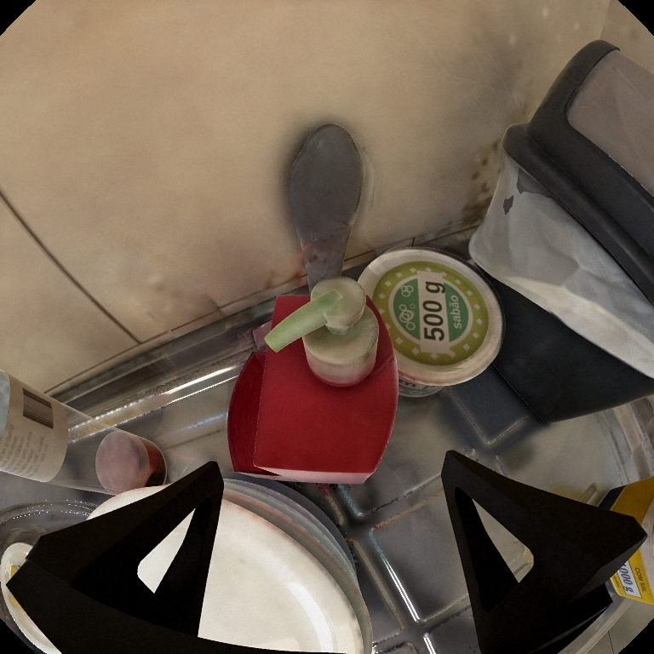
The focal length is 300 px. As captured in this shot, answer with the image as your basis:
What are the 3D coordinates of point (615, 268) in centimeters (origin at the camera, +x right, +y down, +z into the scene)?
(16.3, -3.3, 11.3)

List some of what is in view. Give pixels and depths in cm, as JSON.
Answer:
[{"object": "grey utensil", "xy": [339, 168], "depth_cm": 18.0}]

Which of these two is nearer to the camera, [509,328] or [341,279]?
[341,279]

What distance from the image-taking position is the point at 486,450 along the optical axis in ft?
0.809

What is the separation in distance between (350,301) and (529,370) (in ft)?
0.743

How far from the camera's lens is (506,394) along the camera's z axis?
0.271 meters

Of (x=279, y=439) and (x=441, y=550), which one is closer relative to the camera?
(x=279, y=439)

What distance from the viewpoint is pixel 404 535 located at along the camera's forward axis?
8.42 inches

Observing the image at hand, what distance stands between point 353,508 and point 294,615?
12.5 centimetres

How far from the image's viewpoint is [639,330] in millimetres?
106

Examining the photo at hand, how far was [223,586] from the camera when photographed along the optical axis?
120mm

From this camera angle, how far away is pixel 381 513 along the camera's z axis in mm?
226

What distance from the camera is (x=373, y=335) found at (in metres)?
0.122

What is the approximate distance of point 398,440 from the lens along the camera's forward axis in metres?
0.257

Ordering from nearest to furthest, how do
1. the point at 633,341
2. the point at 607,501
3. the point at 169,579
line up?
the point at 169,579 < the point at 633,341 < the point at 607,501

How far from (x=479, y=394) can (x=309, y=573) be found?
0.232m

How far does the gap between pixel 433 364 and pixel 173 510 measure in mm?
189

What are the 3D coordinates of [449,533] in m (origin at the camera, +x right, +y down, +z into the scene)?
(0.109, 0.185, 0.211)
